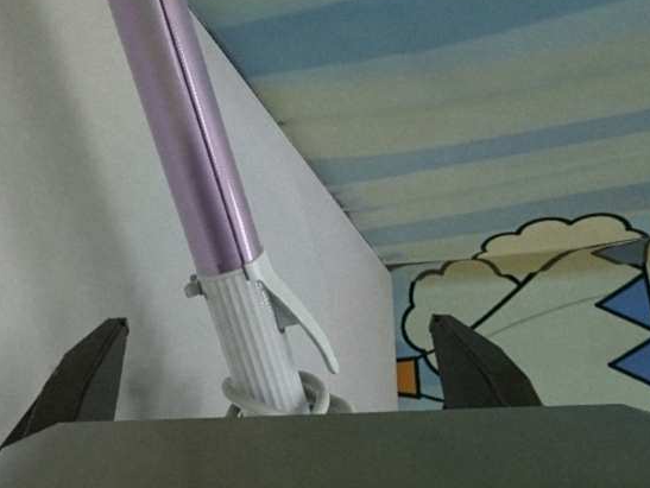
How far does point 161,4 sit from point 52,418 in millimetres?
140

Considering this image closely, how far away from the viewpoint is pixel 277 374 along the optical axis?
218 mm

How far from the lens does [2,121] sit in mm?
191

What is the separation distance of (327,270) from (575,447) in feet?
1.70

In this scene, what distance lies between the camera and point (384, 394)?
690mm

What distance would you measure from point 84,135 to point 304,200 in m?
0.29

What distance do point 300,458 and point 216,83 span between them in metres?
0.37

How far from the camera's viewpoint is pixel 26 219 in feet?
0.66

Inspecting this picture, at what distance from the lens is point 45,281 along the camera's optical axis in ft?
0.68

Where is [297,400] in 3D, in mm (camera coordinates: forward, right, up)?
(228, -14, -65)

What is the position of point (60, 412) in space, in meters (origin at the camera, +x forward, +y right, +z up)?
(0.094, -0.049, -0.031)

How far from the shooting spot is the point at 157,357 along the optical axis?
27.5cm

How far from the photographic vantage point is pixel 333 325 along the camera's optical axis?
542 millimetres

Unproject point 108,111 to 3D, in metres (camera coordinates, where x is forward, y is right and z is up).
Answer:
(0.251, -0.116, 0.071)

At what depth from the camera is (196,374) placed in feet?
1.01

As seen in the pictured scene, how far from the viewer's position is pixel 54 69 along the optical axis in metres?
0.22

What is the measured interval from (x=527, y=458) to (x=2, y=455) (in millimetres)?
26

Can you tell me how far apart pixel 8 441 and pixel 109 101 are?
0.663ft
